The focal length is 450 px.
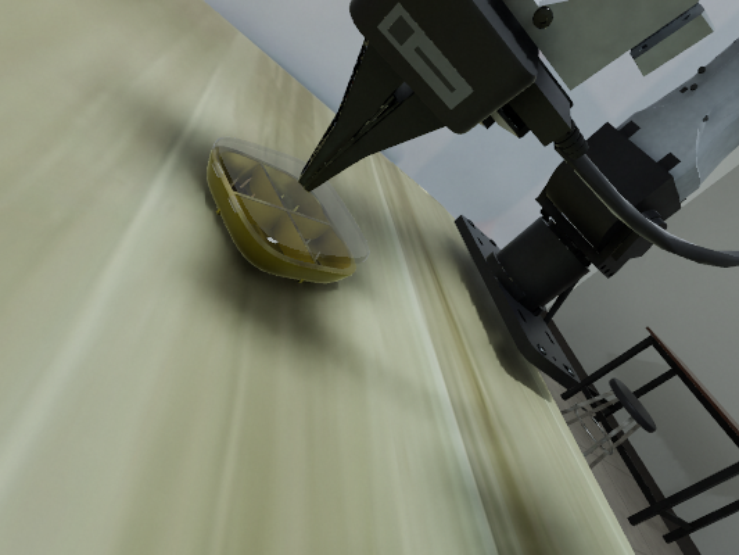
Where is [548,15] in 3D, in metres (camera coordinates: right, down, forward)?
(0.039, -0.058, 0.098)

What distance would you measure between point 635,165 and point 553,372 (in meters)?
0.16

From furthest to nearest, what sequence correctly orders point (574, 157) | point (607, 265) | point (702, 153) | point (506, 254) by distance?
point (506, 254)
point (607, 265)
point (702, 153)
point (574, 157)

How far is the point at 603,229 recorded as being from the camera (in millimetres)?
320

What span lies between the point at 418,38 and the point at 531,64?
27 millimetres

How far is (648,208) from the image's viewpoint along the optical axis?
31.7 centimetres

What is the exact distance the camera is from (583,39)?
0.10 m

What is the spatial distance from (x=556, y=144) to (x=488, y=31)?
4.5 cm

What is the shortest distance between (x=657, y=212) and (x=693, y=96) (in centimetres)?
8.0

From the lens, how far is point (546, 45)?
103 mm

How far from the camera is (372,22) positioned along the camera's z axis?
10.0 centimetres

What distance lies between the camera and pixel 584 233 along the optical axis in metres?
0.34

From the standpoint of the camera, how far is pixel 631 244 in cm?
31.9

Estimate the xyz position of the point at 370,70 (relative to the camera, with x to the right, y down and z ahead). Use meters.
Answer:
(0.000, -0.075, 0.163)

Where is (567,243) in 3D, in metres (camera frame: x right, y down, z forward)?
(0.160, -0.028, 0.359)

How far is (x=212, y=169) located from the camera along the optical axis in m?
0.20

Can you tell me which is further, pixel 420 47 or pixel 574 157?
pixel 574 157

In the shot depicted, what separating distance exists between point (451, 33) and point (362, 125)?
0.08 metres

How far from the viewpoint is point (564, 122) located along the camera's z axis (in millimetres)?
116

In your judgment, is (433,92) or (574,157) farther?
(574,157)

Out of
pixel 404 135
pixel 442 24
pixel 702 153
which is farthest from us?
pixel 702 153

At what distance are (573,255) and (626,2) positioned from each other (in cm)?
28.5

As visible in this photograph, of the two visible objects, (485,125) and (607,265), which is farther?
(607,265)
